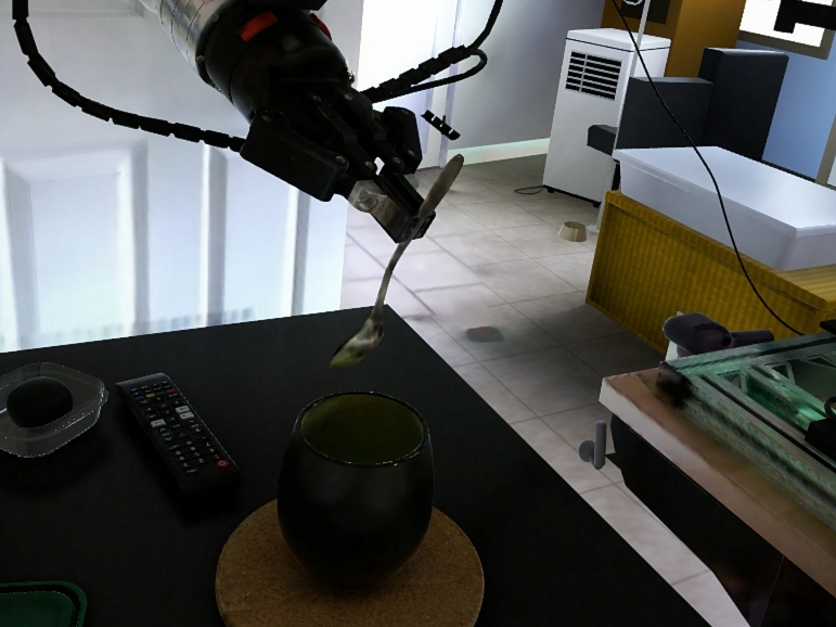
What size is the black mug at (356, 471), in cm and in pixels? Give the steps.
True size ≈ 13.1 cm
Endpoints: (356, 391), (356, 591)
Size in pixels = 591 − 391 = 200 px
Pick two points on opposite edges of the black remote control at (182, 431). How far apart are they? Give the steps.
True size ≈ 4.4 cm
Endpoints: (156, 450), (200, 419)
Size in pixels = √((200 − 156)² + (450 − 419)²) = 54 px
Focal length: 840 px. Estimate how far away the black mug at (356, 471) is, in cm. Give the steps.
Distance = focal length × true size / size in pixels = 840 × 13.1 / 200 = 55.0 cm
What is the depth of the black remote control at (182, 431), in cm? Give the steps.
Distance = focal length × true size / size in pixels = 840 × 4.4 / 54 = 68.4 cm
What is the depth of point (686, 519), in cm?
85.4
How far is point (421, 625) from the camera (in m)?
0.539
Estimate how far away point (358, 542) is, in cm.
51.9
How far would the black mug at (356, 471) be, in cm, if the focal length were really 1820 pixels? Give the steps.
Distance = focal length × true size / size in pixels = 1820 × 13.1 / 200 = 119.2 cm
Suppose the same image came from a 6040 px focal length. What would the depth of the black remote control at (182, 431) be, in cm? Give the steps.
Distance = focal length × true size / size in pixels = 6040 × 4.4 / 54 = 492.1 cm
